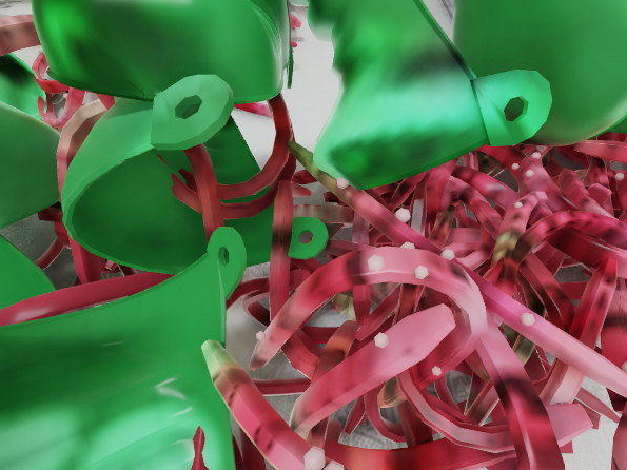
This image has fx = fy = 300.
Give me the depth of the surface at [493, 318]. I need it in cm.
8.6
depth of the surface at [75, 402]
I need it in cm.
9.4
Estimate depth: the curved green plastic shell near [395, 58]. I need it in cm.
7.6
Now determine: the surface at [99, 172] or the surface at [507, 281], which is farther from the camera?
surface at [507, 281]
